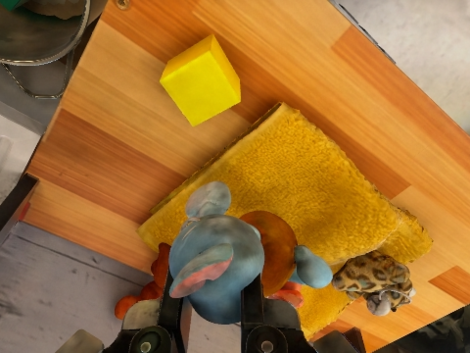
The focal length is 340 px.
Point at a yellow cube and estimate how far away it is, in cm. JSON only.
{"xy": [208, 67], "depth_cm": 15.9}
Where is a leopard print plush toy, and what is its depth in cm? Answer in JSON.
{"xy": [384, 281], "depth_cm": 23.1}
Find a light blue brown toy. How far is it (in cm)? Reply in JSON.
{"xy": [242, 251], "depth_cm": 11.2}
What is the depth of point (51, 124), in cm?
20.9
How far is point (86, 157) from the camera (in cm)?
22.4
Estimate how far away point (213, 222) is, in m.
0.120
